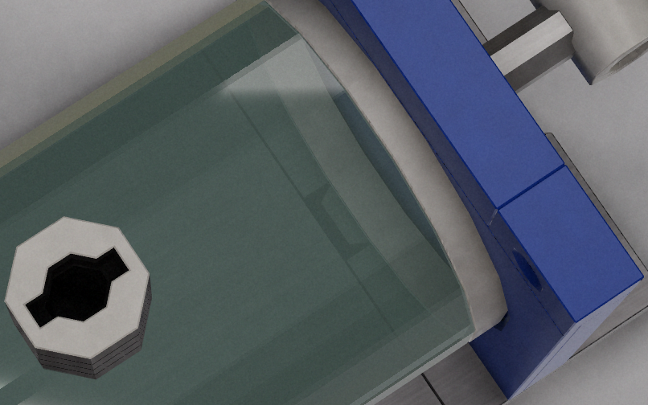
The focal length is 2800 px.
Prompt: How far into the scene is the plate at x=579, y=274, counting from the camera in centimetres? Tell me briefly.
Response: That's 52.4 centimeters.

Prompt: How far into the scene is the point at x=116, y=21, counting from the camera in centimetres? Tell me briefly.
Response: That's 66.9 centimeters.

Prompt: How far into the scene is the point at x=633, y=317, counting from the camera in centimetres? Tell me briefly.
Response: That's 64.4 centimeters.

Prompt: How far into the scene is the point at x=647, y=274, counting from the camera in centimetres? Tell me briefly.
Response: That's 64.4 centimeters.

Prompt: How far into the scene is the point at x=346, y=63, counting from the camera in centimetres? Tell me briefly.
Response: That's 55.3 centimeters.

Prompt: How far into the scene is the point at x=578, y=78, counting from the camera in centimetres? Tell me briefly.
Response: That's 67.1 centimeters.

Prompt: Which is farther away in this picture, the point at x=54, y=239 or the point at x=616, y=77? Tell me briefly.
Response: That's the point at x=616, y=77.

